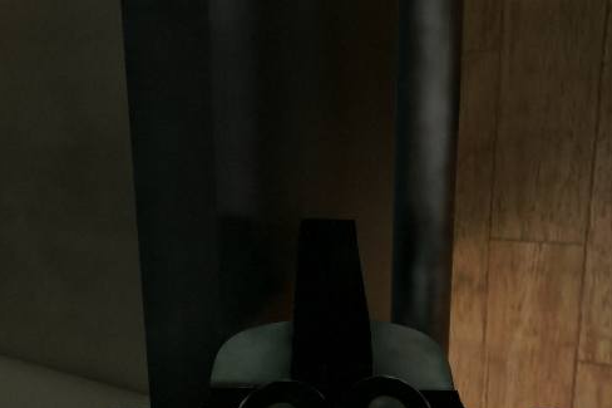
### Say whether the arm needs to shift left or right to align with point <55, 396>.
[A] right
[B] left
[B] left

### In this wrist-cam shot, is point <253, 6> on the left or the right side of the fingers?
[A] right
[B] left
[B] left

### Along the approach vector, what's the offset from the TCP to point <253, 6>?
0.7 inches

